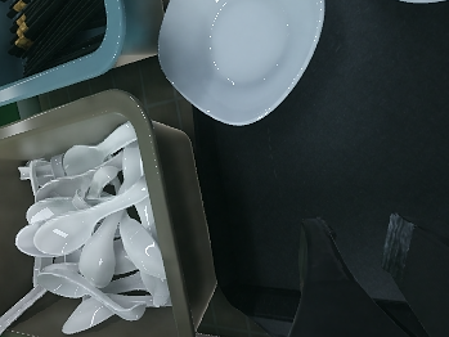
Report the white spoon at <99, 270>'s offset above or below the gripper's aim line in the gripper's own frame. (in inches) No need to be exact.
down by 5 inches
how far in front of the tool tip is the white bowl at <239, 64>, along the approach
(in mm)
174 millimetres
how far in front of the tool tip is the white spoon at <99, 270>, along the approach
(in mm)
141 millimetres
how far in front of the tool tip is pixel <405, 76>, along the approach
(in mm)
118 millimetres
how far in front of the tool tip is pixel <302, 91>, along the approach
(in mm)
148 millimetres
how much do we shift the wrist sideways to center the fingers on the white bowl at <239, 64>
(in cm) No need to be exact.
left by 4 centimetres
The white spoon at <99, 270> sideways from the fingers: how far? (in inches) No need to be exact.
left by 7 inches
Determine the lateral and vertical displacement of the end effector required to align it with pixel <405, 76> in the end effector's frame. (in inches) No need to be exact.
right by 3 inches, up by 2 inches
